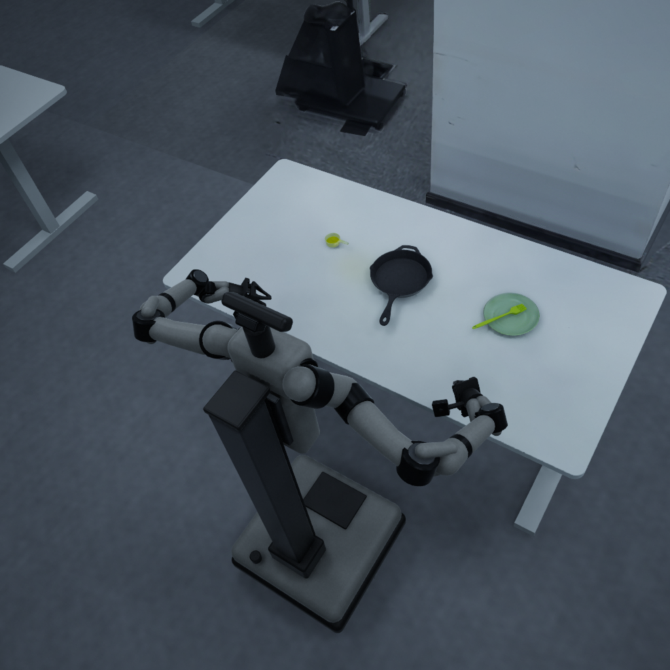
Camera-to-green plate @ (509, 323) range?
2.24 metres

In terms of distance to the camera, which is greater: the point at (489, 303) or the point at (291, 215)?
the point at (291, 215)

Please tell me the depth of the point at (291, 305) as seen from the camera.
2.39 metres

i need the depth for the black cast iron frying pan @ (414, 267)
2.43 metres

What's the distance between the black cast iron frying pan @ (414, 267) and the green plate @ (509, 323)?
0.40 metres

